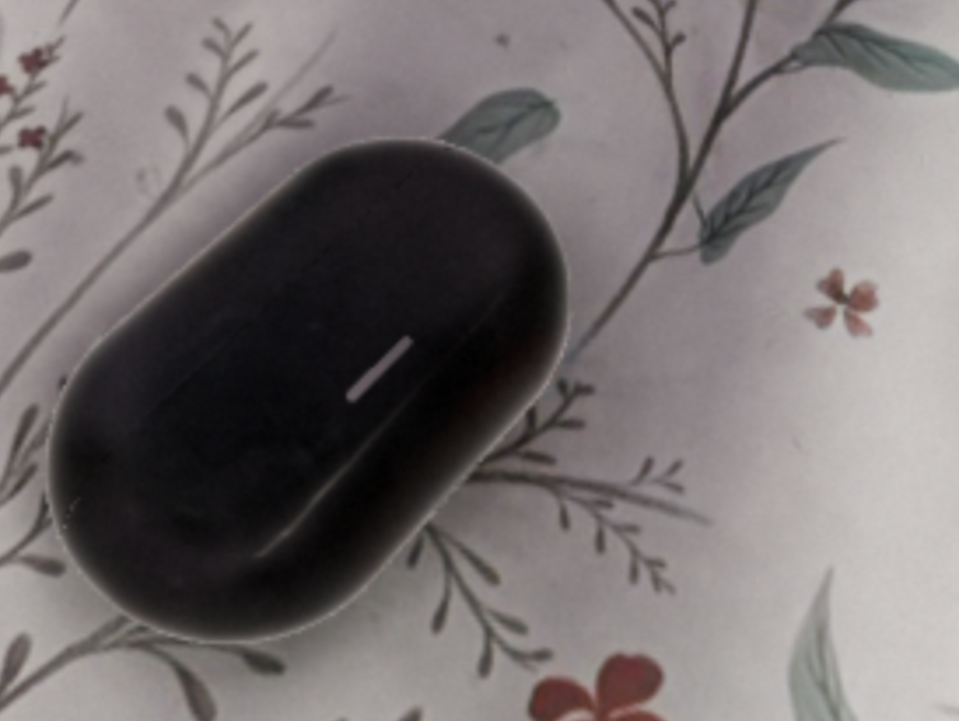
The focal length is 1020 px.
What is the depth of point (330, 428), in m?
0.101
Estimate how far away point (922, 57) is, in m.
0.161
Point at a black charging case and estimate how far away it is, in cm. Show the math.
Pixel: (397, 348)
Edges: (101, 595), (514, 182)
Size in the image = √((514 − 101)² + (595 − 182)²) = 584 px
Real size ≈ 6.3 cm
Distance = focal length × real size / size in the image = 1020 × 6.3 / 584 = 11.0 cm
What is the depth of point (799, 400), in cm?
13.5
